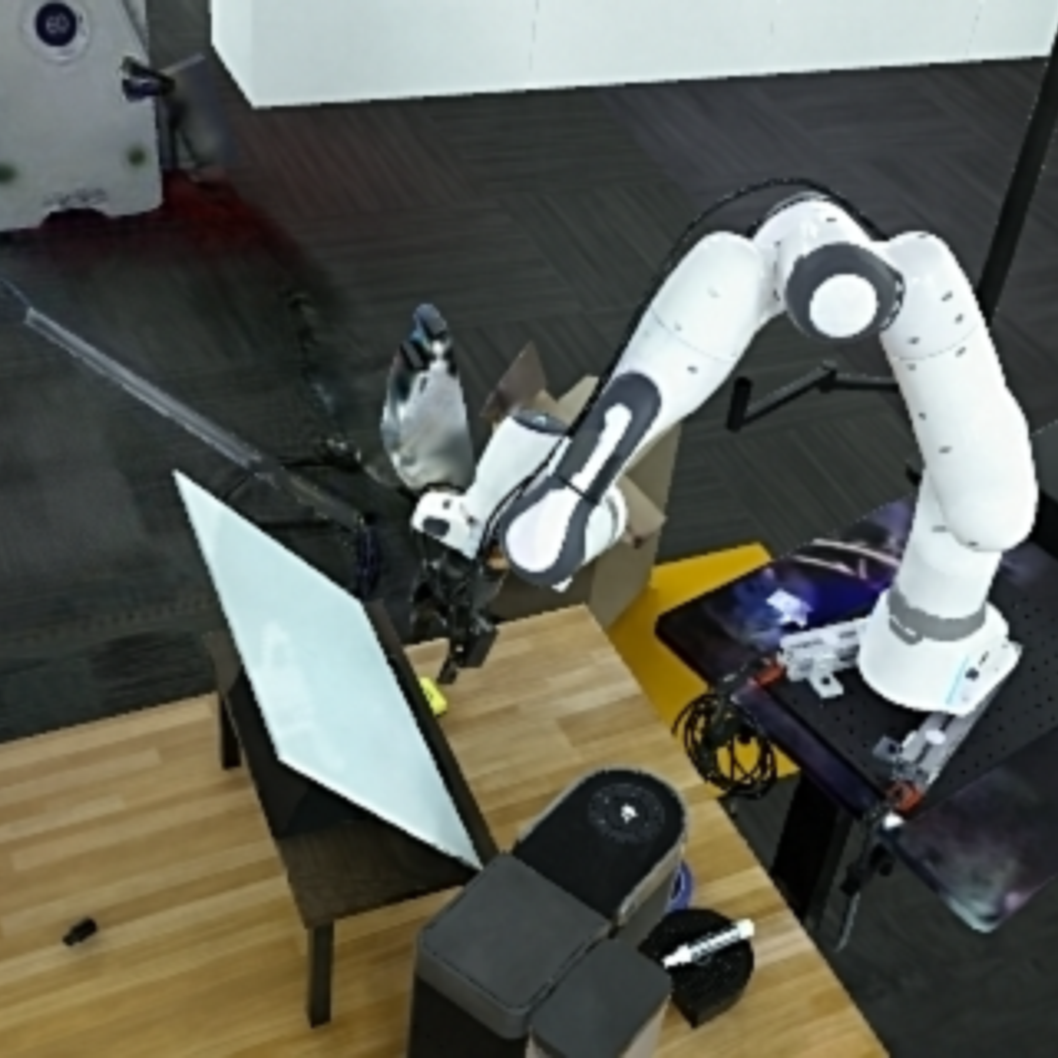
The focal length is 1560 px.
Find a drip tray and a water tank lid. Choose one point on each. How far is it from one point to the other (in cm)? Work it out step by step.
Drip tray: at (722, 980), depth ≈ 166.7 cm
Water tank lid: at (590, 1000), depth ≈ 130.0 cm
Offset across the image ≈ 14.9 cm
Depth offset = 166.7 - 130.0 = 36.7 cm
Distance = √(offset across the image² + depth offset²) = √(14.9² + 36.7²) = 39.6 cm
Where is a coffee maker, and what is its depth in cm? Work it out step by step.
Position in the image: (583, 861)
Edges: (484, 866), (578, 963)
Apparent size = √((578 - 484)² + (963 - 866)²) = 135 px
Real size ≈ 12.4 cm
Depth = focal length × real size / apparent size = 1560 × 12.4 / 135 = 143.3 cm
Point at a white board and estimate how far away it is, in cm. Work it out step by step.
Position in the image: (309, 636)
Edges: (228, 704), (382, 650)
Apparent size = √((382 - 228)² + (704 - 650)²) = 163 px
Real size ≈ 16.9 cm
Depth = focal length × real size / apparent size = 1560 × 16.9 / 163 = 161.7 cm
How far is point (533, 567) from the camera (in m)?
1.66
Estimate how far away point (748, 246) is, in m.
1.61
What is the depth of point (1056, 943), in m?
2.75
